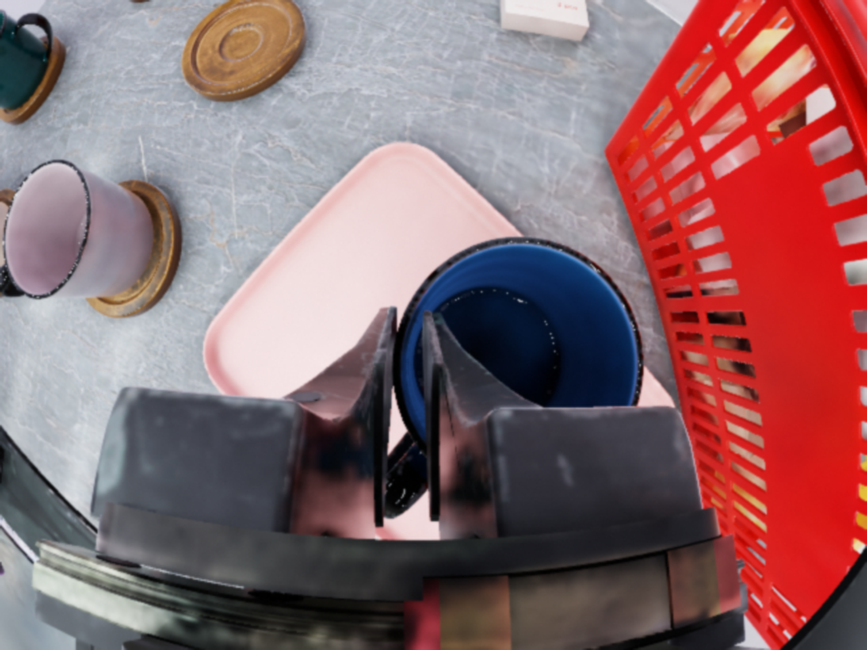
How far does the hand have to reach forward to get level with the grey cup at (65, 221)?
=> 11.4cm.
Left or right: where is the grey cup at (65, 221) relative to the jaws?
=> Left.
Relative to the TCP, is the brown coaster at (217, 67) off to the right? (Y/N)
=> N.
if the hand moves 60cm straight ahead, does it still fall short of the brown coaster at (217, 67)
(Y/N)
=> N.
